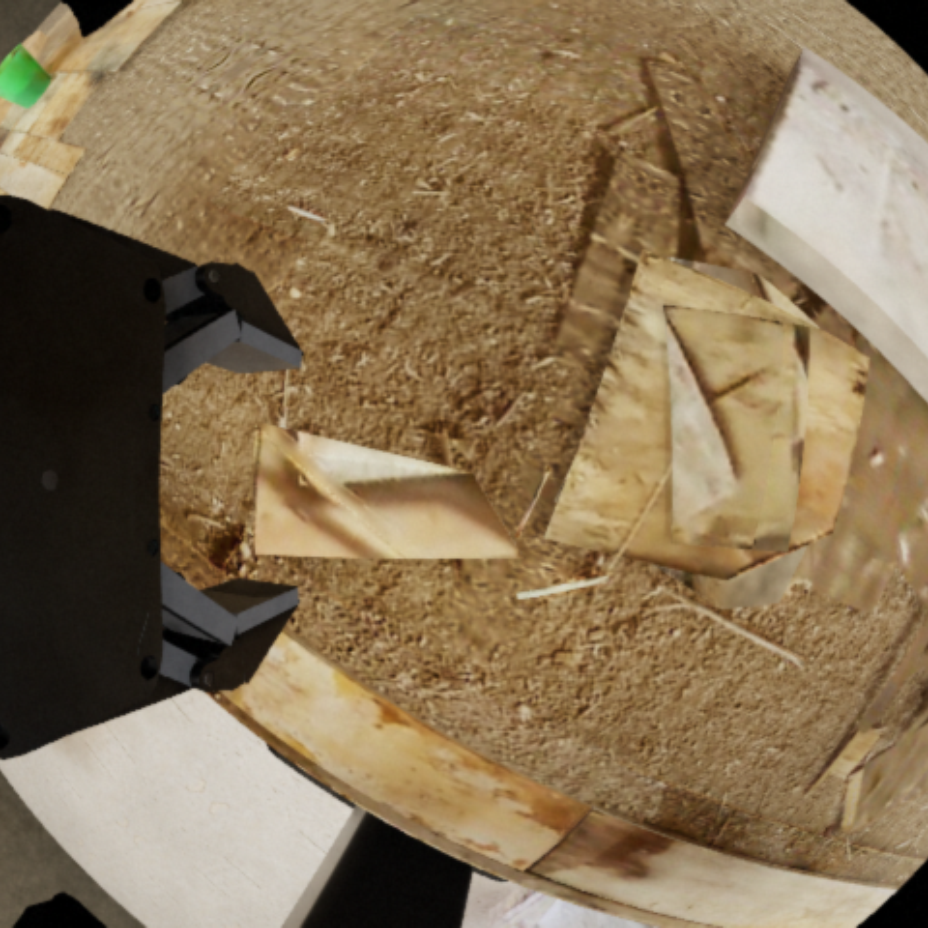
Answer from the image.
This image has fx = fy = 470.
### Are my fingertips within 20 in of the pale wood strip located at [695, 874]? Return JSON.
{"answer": true}

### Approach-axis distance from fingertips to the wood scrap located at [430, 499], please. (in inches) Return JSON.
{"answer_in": 2.2}

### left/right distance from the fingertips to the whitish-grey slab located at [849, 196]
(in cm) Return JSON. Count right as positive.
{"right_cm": 26.7}

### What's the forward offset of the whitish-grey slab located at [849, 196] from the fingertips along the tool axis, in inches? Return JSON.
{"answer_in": 1.3}

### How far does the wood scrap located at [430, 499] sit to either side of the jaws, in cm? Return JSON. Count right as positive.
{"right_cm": 4.5}

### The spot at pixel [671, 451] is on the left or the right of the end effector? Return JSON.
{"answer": "right"}

